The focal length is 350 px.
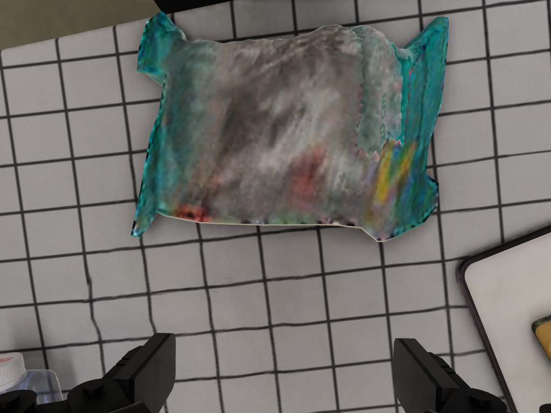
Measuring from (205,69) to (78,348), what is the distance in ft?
0.808

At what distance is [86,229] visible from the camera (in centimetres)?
28.1

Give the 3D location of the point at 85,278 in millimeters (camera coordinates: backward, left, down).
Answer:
(-282, 155, 59)

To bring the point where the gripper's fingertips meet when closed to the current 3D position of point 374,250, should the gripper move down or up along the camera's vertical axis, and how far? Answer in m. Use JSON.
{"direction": "up", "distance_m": 0.025}

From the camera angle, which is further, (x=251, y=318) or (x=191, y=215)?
(x=251, y=318)

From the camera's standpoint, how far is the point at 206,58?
243mm

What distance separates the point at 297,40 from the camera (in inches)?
9.23

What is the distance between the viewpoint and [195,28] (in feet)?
0.889

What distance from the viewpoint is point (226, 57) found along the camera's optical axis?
9.44 inches

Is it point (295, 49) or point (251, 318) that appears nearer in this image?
point (295, 49)

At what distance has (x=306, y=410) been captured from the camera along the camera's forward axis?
285 mm

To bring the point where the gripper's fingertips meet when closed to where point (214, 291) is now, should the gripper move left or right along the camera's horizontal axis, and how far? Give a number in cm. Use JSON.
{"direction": "left", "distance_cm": 5.3}

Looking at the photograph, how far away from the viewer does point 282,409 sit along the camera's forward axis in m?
0.285

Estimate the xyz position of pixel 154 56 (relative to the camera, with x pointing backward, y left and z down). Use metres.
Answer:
(-0.254, 0.089, -0.110)

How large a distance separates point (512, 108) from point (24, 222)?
0.399 metres

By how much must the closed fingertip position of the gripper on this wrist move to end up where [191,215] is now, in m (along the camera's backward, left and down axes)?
(-0.114, 0.065, -0.053)

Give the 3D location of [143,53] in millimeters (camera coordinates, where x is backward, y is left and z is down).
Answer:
(-255, 97, -113)

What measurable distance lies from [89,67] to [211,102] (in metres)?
0.114

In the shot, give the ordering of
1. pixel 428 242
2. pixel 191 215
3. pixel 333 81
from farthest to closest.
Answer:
pixel 428 242
pixel 191 215
pixel 333 81

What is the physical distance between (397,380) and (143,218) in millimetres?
199

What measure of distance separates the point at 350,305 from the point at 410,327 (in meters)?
0.052

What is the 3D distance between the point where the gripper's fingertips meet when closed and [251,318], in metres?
0.146

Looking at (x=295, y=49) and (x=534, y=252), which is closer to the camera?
(x=295, y=49)

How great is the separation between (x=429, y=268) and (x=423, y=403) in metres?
0.189

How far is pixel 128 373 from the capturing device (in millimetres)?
102

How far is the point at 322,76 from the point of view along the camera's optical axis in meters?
0.231

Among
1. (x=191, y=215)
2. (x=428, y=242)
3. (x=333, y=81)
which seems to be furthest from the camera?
(x=428, y=242)
